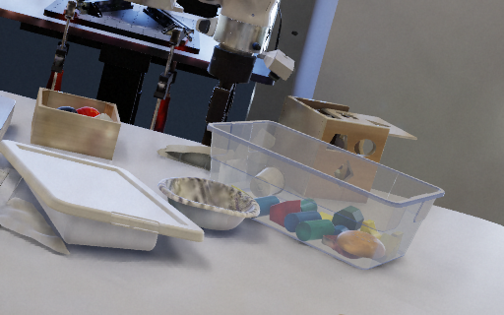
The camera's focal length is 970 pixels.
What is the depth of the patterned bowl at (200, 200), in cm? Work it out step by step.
Actual size ≈ 13.2 cm
Opposite edges: (158, 187), (248, 217)
Size in the image = √((248 − 158)² + (217 − 187)²) = 95 px
Depth = focal length × actual size / size in the image = 970 × 13.2 / 95 = 134.8 cm
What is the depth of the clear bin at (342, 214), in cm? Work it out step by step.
Actual size ≈ 32.9 cm
Opposite edges: (210, 152), (415, 234)
Size in the image = √((415 − 210)² + (234 − 152)²) = 221 px
Depth = focal length × actual size / size in the image = 970 × 32.9 / 221 = 144.4 cm
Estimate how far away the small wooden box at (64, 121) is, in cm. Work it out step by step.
Actual size ≈ 13.7 cm
Opposite edges: (33, 114), (118, 133)
Size in the image = √((118 − 33)² + (133 − 114)²) = 87 px
Depth = focal length × actual size / size in the image = 970 × 13.7 / 87 = 152.7 cm
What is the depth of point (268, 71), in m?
1.905
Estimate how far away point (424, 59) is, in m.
2.868
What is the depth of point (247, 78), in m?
1.630
